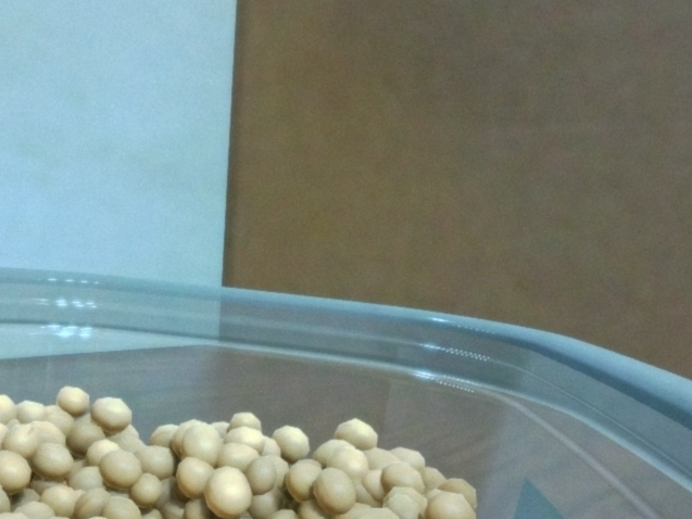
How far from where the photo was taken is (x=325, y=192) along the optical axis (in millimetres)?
583

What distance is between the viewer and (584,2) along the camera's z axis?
0.49m

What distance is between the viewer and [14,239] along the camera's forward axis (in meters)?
0.47

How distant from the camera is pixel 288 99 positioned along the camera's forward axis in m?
0.60

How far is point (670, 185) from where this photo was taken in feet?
1.54

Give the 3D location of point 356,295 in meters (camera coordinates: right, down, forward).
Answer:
(0.006, 0.026, 0.572)

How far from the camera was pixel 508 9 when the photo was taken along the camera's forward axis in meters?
0.51

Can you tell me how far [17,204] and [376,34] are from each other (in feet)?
0.85

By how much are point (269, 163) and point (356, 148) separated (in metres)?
0.07

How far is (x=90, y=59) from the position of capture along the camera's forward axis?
1.653 feet

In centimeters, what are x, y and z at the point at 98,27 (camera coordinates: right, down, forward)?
(-15.5, -14.5, 50.7)

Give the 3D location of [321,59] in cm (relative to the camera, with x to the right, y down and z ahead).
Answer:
(-1.9, -13.9, 58.2)

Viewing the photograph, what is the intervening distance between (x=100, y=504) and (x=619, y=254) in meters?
0.41

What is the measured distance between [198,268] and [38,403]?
0.47 metres

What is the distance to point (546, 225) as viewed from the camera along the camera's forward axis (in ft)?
1.65

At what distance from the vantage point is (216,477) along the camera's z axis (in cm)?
12.7
